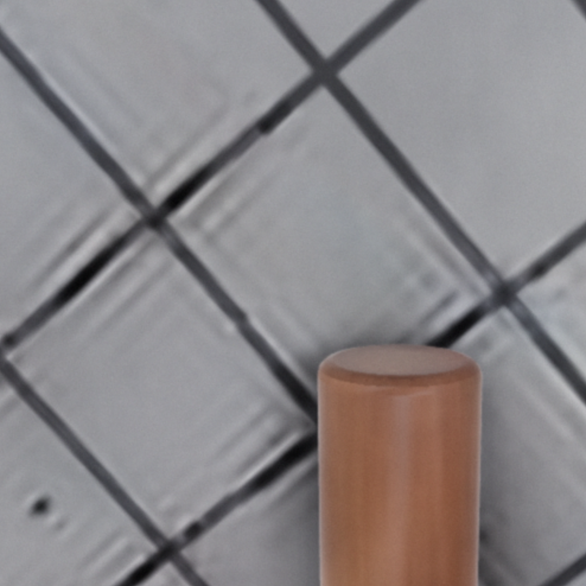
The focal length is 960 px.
**Please report the distance between the lens and the point at 532,104.
A: 23.6 cm
B: 10.4 cm
C: 15.6 cm
D: 6.9 cm**
C

**How far away from the viewer does the point at 57,379 sit?
A: 30.2 cm
B: 17.1 cm**
B

**Need depth of the point at 236,483 from the camera.
A: 11.9 cm
B: 17.2 cm**
B

**26 cm — is the point at 78,364 closer than that to the camera?
A: No
B: Yes**
B

**In this picture, how far from the camera is the point at 501,78?
A: 33.3 cm
B: 22.8 cm
C: 10.7 cm
D: 15.6 cm**
D

**From the camera, how far is the point at 152,475?
A: 8.5 cm
B: 17.3 cm**
B

